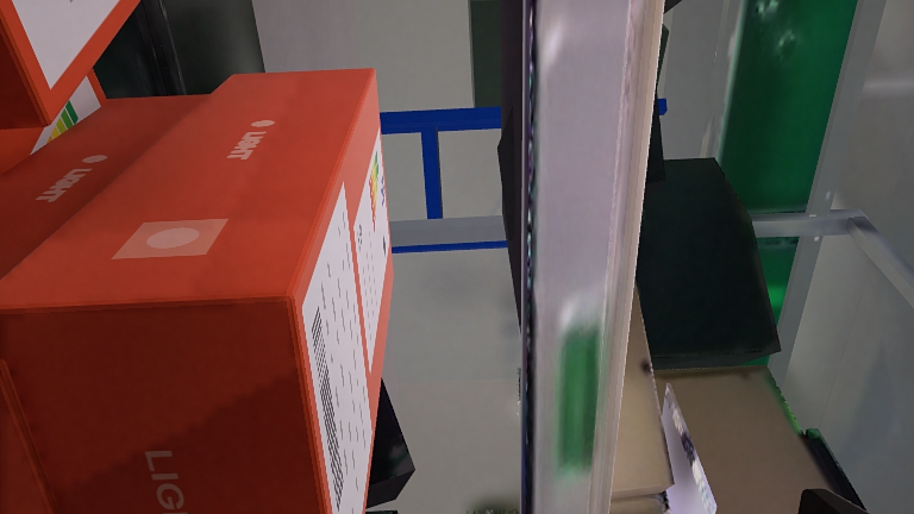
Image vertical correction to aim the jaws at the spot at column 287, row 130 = up
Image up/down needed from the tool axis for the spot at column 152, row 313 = up
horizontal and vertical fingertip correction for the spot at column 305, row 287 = left 3 cm and up 2 cm
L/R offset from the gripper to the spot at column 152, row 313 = left 6 cm
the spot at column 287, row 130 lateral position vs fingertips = left 5 cm
